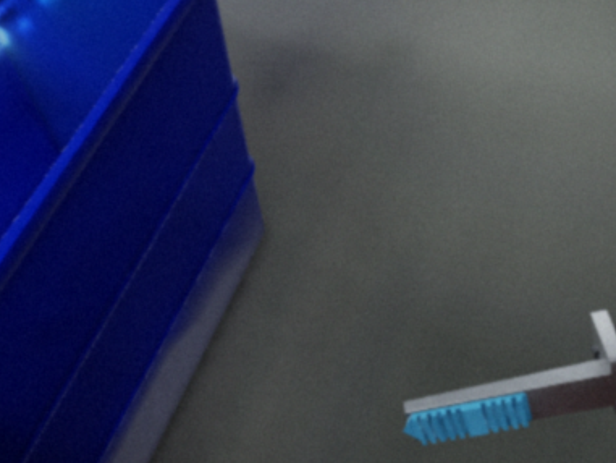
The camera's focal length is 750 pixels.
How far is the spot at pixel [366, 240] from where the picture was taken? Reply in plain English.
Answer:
The depth is 4.6 feet.
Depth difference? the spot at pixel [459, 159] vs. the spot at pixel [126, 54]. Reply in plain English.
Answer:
by 0.8 feet
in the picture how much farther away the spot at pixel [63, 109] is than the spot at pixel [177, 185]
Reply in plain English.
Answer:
About 1.4 feet further away.
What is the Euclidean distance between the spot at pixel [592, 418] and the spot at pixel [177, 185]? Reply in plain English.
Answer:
2.3 feet or so.
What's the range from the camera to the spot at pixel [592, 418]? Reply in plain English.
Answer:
It's roughly 3.8 feet from the lens.
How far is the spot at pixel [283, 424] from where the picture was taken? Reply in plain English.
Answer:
Close to 3.9 feet.
